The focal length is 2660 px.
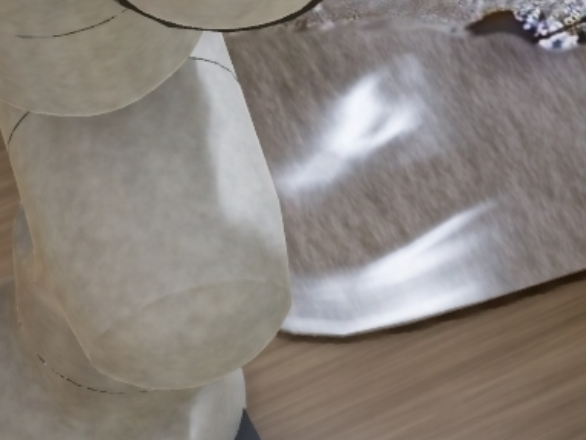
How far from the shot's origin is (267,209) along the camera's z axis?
3.818 feet

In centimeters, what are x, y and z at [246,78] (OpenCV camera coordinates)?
(-2.8, -8.6, 161.6)

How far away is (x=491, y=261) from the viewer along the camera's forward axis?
1575 millimetres

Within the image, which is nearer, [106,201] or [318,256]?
[106,201]

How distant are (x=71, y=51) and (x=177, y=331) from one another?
0.161m

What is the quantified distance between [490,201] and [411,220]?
0.158 feet

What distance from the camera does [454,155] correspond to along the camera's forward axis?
1.602 meters

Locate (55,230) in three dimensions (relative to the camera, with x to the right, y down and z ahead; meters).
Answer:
(-0.103, 0.005, 1.156)

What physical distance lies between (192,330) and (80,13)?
0.188m

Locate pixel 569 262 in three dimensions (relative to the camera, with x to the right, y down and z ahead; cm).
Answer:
(16.4, 2.5, 158.1)

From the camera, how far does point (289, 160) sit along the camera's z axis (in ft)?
5.235

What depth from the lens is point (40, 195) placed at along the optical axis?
1.166m

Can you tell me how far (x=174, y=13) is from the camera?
880 mm

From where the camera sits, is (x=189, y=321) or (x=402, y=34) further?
(x=402, y=34)

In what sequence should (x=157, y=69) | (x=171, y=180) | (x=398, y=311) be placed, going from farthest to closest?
(x=398, y=311) → (x=171, y=180) → (x=157, y=69)

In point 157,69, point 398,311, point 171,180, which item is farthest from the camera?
point 398,311

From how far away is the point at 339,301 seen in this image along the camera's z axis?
156.3 centimetres

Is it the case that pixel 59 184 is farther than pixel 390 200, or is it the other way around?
pixel 390 200

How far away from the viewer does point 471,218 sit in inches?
62.34

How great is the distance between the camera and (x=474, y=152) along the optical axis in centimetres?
160.3

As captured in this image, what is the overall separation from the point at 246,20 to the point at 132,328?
0.280 meters

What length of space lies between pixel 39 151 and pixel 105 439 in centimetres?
27.1

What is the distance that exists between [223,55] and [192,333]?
0.455ft
